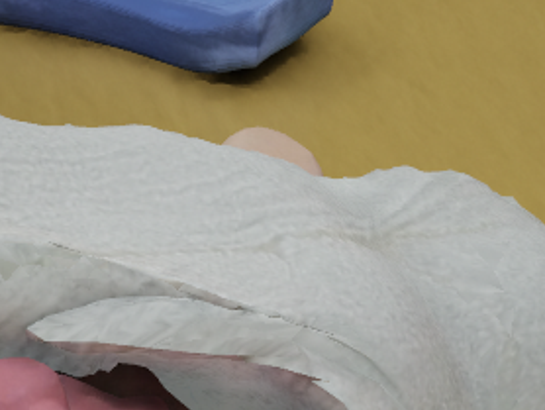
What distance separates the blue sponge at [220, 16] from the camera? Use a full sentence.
From where the picture was taken, the blue sponge at [220, 16] is about 0.970 m away.
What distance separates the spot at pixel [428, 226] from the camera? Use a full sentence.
From where the picture was taken, the spot at pixel [428, 226] is about 0.688 m away.
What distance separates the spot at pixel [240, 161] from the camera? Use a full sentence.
From where the picture was taken, the spot at pixel [240, 161] is about 0.667 m away.
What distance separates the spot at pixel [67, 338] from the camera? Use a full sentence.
From where the picture was taken, the spot at pixel [67, 338] is about 0.635 m away.
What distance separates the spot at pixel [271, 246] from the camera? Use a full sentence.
From where the picture was taken, the spot at pixel [271, 246] is about 0.655 m away.
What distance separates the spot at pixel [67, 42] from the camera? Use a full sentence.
From where the picture was taken, the spot at pixel [67, 42] is about 0.991 m away.
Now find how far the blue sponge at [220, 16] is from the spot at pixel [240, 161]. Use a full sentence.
Between the spot at pixel [240, 161] and the blue sponge at [220, 16], the distance is 0.308 m.
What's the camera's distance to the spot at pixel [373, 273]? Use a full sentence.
From the viewpoint of this photo, the spot at pixel [373, 273] is 0.655 m away.
